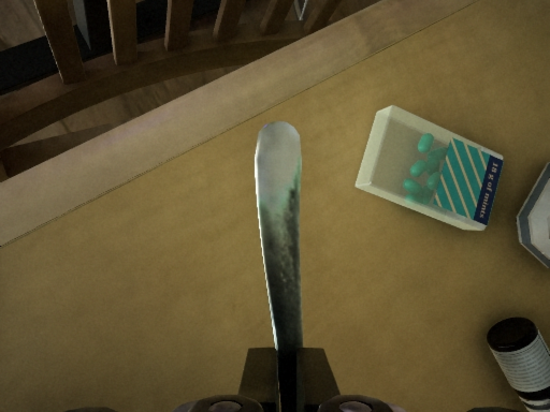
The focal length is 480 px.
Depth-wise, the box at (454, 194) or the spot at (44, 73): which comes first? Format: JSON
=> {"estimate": "box at (454, 194)"}
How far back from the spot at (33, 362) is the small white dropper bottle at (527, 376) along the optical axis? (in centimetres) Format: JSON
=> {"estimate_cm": 5.1}
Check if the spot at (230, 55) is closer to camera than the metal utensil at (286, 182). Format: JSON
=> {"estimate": false}
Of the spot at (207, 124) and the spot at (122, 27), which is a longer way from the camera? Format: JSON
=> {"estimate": "spot at (122, 27)"}
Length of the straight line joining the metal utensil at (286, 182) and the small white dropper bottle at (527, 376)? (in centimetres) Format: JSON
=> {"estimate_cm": 20.2}
